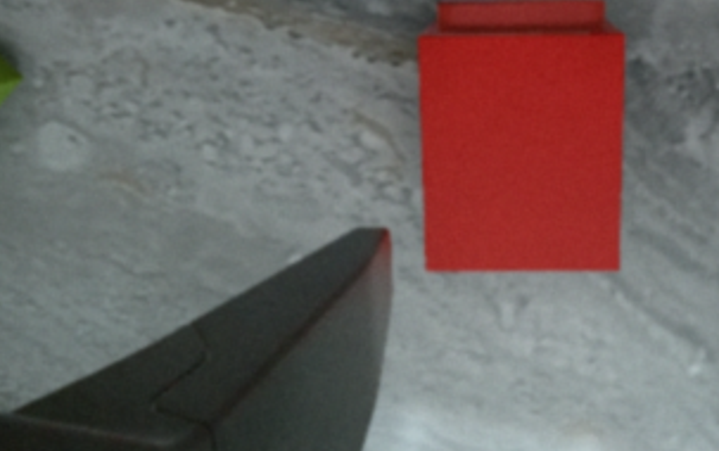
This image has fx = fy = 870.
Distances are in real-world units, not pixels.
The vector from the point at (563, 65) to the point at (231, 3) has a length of 3 inches.
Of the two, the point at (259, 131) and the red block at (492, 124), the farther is the point at (259, 131).
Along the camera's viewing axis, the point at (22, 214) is 7 inches out.
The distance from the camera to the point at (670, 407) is 7 inches.
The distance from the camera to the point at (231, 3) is 7 inches.
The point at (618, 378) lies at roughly 7 inches from the camera.
